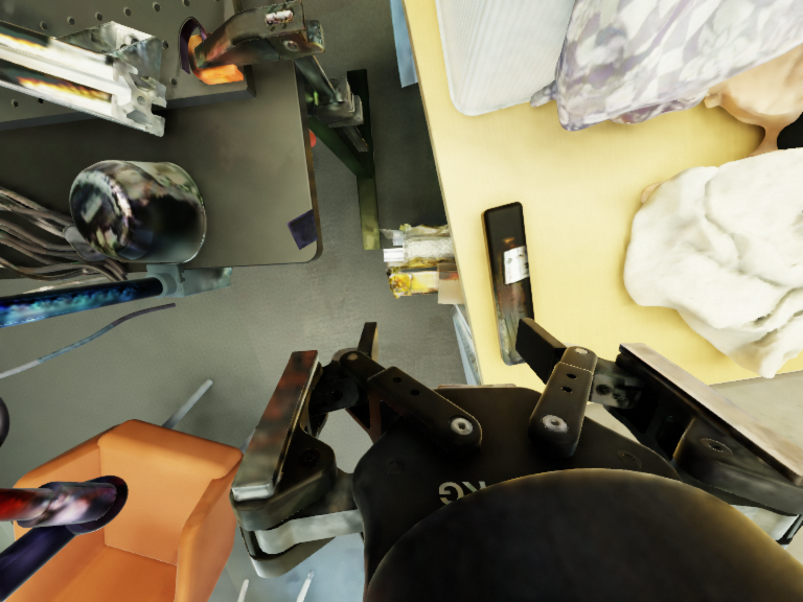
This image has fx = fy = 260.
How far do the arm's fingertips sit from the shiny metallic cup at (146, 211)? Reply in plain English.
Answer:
Distance from the claw tips to the shiny metallic cup at (146, 211) is estimated at 24.6 centimetres.
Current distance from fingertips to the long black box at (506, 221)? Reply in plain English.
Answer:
The distance from the fingertips to the long black box at (506, 221) is 18.8 centimetres.
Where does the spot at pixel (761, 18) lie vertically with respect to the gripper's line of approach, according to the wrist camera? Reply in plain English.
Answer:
Measured in the wrist cam image, the spot at pixel (761, 18)'s vertical distance from the end effector's aim line is 17.7 centimetres up.
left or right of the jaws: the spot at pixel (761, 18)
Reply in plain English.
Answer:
Horizontally, the spot at pixel (761, 18) is offset from the gripper to the right.
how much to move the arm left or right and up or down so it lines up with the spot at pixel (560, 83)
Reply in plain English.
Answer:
The gripper is lined up with the spot at pixel (560, 83) once it moves 10.4 centimetres right and 17.0 centimetres up.
